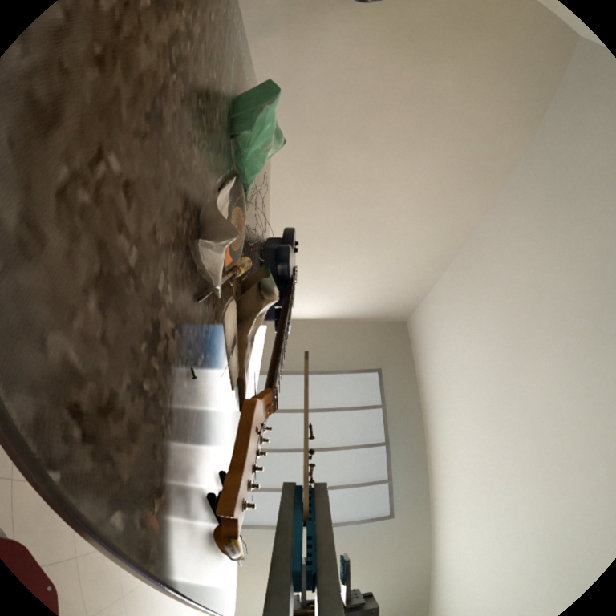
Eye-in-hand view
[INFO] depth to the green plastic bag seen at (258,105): 0.266 meters.
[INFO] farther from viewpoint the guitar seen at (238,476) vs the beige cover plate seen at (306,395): The guitar.
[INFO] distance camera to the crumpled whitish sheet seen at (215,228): 0.211 meters.
